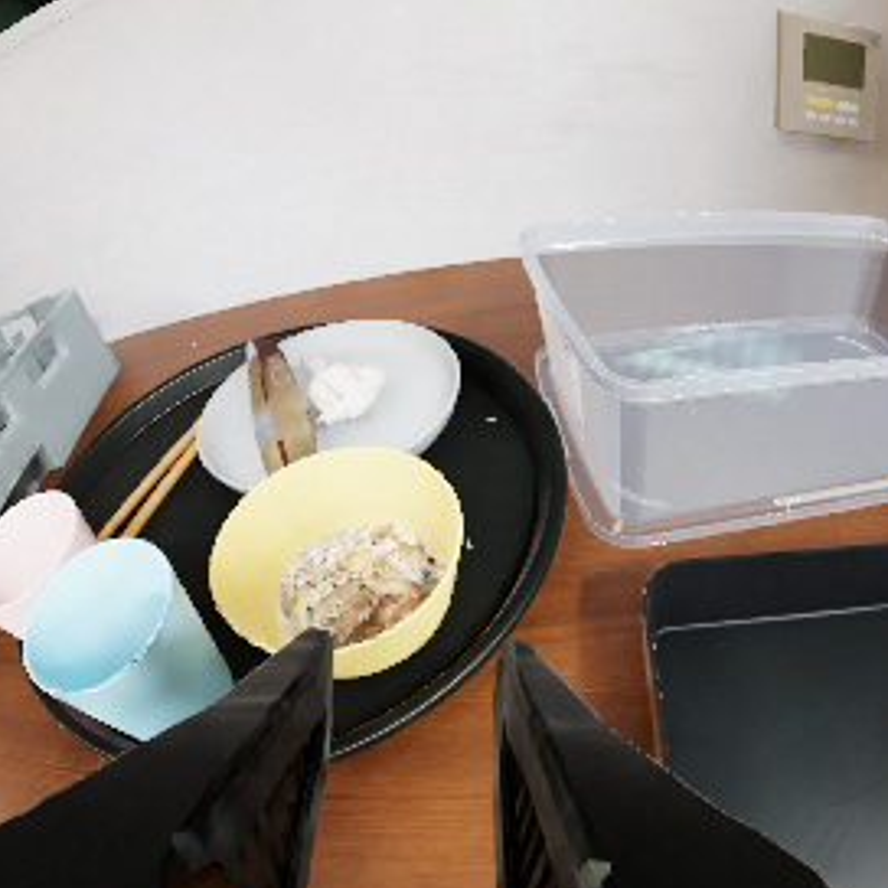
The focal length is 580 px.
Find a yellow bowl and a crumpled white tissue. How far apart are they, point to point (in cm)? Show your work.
Yellow bowl: pixel (305, 484), depth: about 30.5 cm
Crumpled white tissue: pixel (328, 390), depth: about 37.8 cm
Offset across the image: about 6.7 cm
Depth offset = 37.8 - 30.5 = 7.3 cm
Straight-line distance = sqrt(offset across the image^2 + depth offset^2) = sqrt(6.7^2 + 7.3^2) = 9.9 cm
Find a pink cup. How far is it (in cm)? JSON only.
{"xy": [60, 530], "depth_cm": 28.4}
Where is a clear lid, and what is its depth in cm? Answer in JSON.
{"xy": [690, 523], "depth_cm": 29.0}
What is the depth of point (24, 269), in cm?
51.7
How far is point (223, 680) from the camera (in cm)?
25.2
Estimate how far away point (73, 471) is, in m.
0.394
